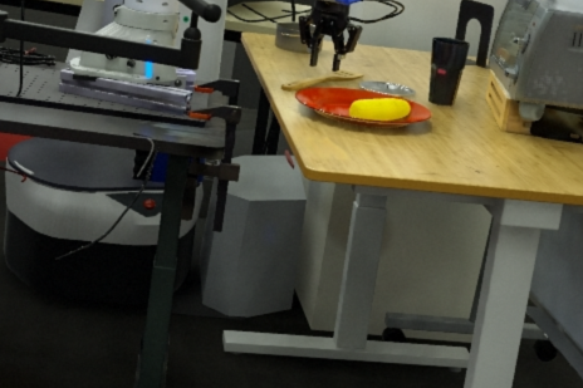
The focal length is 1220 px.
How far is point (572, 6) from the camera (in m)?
2.331
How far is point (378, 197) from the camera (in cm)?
312.1
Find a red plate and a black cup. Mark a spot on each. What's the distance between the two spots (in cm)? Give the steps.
Red plate: at (329, 104), depth ~ 235.4 cm
Black cup: at (445, 92), depth ~ 249.0 cm
Offset across the image ~ 24.1 cm
Depth offset = 249.0 - 235.4 = 13.6 cm
Distance = sqrt(offset across the image**2 + depth offset**2) = sqrt(24.1**2 + 13.6**2) = 27.7 cm
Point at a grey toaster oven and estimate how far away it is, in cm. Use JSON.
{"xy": [544, 68], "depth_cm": 226.1}
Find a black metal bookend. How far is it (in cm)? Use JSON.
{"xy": [475, 9], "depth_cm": 302.1}
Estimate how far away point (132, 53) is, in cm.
202.6
